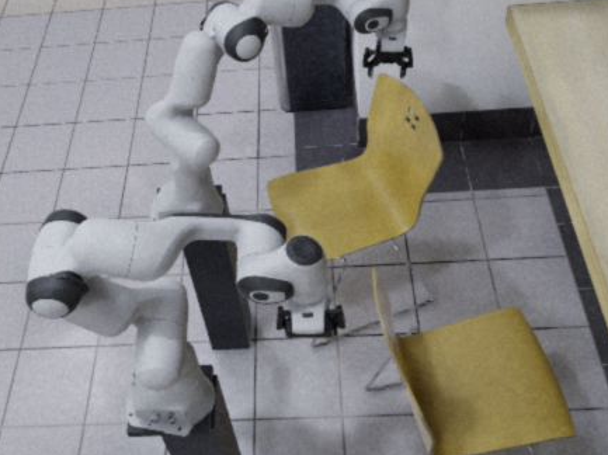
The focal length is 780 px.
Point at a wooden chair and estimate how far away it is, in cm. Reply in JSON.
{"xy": [510, 375], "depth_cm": 220.3}
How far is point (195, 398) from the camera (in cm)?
185.4
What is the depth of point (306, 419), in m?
2.645
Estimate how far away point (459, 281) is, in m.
2.952
